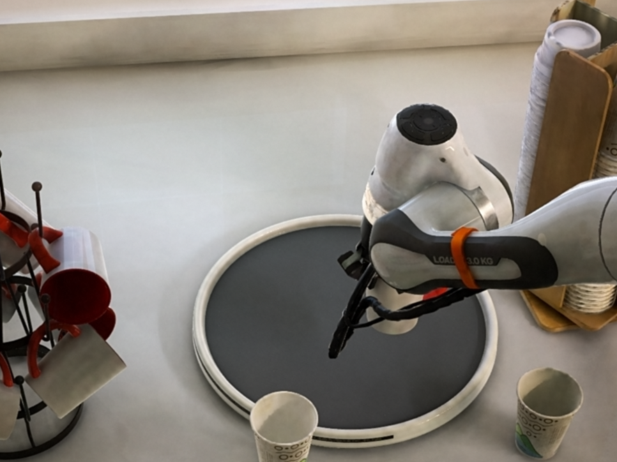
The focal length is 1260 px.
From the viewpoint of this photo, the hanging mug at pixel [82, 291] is 5.4 ft away.
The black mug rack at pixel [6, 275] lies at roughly 5.1 ft from the camera.
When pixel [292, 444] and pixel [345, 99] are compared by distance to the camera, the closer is pixel [292, 444].
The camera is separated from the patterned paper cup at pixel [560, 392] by 5.7 ft.
